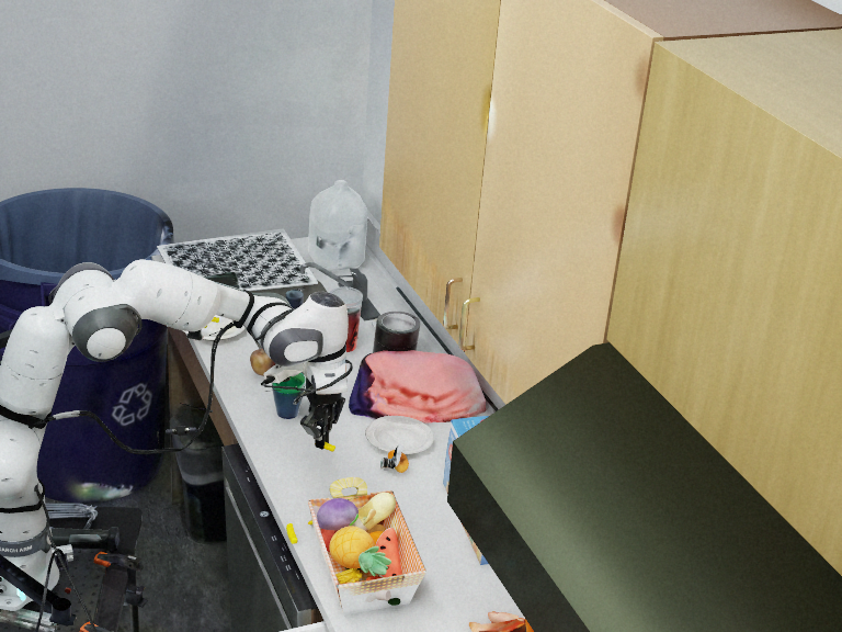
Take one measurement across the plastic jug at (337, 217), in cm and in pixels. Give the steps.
Physical span ≈ 26.1 cm
Edges: (337, 179), (337, 271)
Span in the image = 271 − 179 = 92 px
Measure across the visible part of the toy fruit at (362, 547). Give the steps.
Physical span ≈ 7.3 cm
Edges: (352, 568), (369, 534)
Span in the image = √((369 − 352)² + (568 − 534)²) = 38 px
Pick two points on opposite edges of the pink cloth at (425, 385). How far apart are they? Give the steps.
Physical span ≈ 26.9 cm
Edges: (368, 388), (478, 384)
Span in the image = √((478 − 368)² + (388 − 384)²) = 110 px
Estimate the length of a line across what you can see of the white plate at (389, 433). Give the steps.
Physical span ≈ 16.1 cm
Edges: (365, 430), (433, 438)
Span in the image = √((433 − 365)² + (438 − 430)²) = 68 px
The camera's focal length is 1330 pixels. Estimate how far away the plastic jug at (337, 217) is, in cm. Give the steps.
Depth = focal length × physical span / span in the image = 1330 × 26.1 / 92 = 377.3 cm
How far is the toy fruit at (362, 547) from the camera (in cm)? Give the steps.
Depth = focal length × physical span / span in the image = 1330 × 7.3 / 38 = 255.5 cm
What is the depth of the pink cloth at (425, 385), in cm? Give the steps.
Depth = focal length × physical span / span in the image = 1330 × 26.9 / 110 = 325.2 cm
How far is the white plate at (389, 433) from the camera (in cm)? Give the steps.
Depth = focal length × physical span / span in the image = 1330 × 16.1 / 68 = 314.9 cm
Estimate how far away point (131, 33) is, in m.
4.193
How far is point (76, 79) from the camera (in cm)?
419.7
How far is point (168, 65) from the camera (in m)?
4.292
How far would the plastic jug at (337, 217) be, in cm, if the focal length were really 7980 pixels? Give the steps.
Depth = focal length × physical span / span in the image = 7980 × 26.1 / 92 = 2263.9 cm
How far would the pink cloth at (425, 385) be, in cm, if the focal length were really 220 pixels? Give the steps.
Depth = focal length × physical span / span in the image = 220 × 26.9 / 110 = 53.8 cm
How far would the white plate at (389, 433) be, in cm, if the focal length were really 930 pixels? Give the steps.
Depth = focal length × physical span / span in the image = 930 × 16.1 / 68 = 220.2 cm
